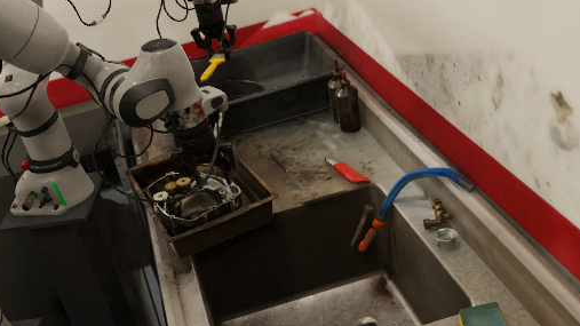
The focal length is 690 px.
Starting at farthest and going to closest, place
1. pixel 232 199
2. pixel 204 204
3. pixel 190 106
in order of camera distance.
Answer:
1. pixel 204 204
2. pixel 232 199
3. pixel 190 106

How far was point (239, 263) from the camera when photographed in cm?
172.1

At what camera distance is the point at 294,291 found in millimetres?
1808

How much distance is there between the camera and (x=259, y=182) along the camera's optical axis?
1674 millimetres

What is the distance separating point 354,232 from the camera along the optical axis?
5.816 ft

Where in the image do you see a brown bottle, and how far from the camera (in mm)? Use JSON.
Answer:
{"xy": [351, 105], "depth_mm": 1907}

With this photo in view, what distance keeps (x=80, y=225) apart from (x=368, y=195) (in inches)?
29.99

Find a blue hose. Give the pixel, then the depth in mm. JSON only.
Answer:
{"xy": [462, 181], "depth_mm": 1470}

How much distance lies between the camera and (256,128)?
207.3 centimetres

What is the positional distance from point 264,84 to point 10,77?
0.97 meters

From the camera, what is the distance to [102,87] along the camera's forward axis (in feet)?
4.29

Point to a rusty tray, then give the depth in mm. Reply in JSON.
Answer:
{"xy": [253, 215], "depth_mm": 1615}

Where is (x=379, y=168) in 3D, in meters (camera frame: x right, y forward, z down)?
(0.225, 1.776, 0.015)

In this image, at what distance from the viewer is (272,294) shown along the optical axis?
179.4 cm

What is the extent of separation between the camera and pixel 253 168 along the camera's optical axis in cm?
187.7

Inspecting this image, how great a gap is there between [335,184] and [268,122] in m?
0.41

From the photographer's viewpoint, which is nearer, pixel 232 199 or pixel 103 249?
pixel 232 199

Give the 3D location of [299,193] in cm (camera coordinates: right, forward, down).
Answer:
(2.2, 173.6, 7.8)

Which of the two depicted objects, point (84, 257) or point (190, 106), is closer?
point (190, 106)

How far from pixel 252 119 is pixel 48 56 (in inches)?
38.02
